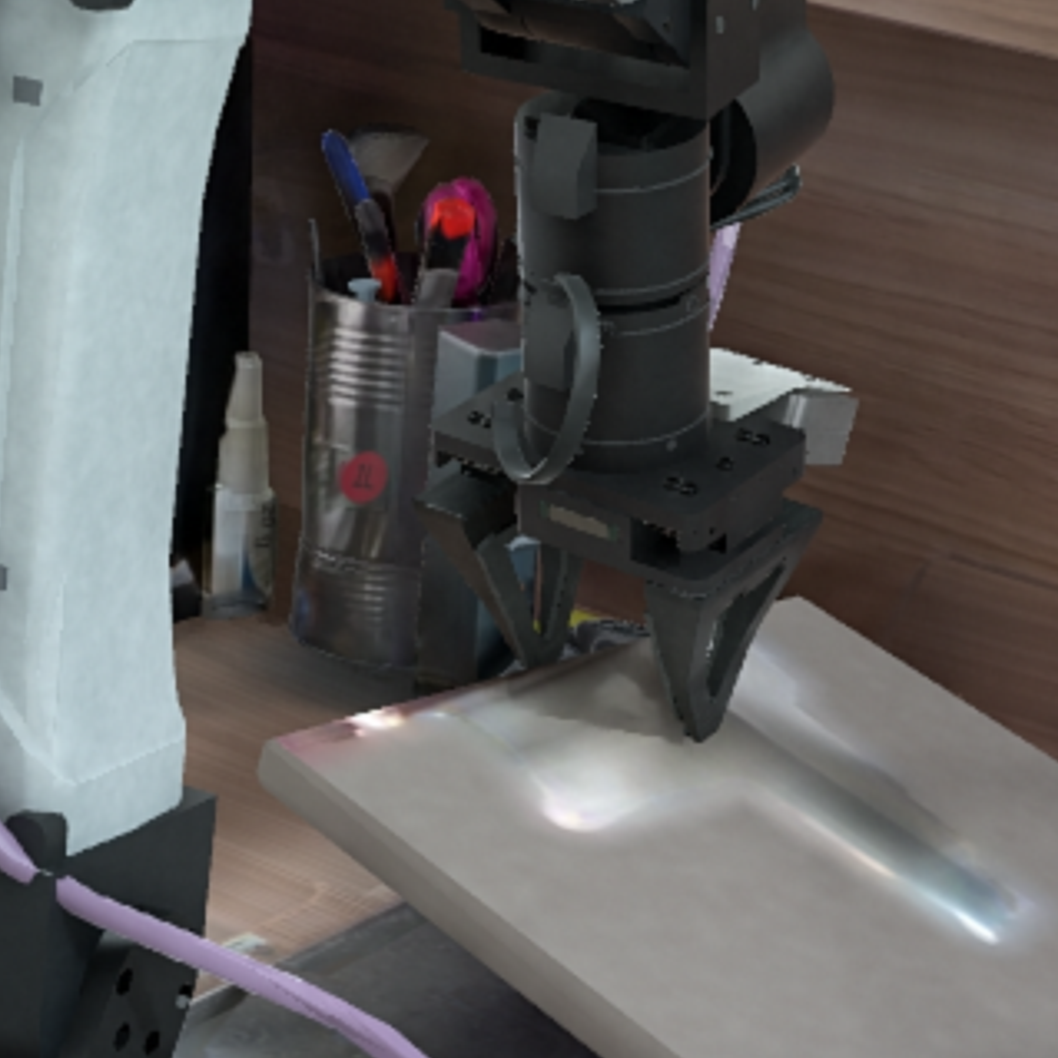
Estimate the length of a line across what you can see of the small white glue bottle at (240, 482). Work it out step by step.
True span ~ 9.4 cm
Edge pixels: (240, 395), (240, 616)
Apparent span = 616 - 395 = 221 px
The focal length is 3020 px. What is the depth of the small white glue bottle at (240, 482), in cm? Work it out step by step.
Distance from the camera = focal length * true span / apparent span = 3020 * 9.4 / 221 = 128.5 cm
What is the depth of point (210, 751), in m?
1.145
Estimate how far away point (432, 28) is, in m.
1.322
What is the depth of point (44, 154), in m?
0.617
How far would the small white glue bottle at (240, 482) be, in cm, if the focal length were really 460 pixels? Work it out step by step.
Distance from the camera = focal length * true span / apparent span = 460 * 9.4 / 221 = 19.6 cm
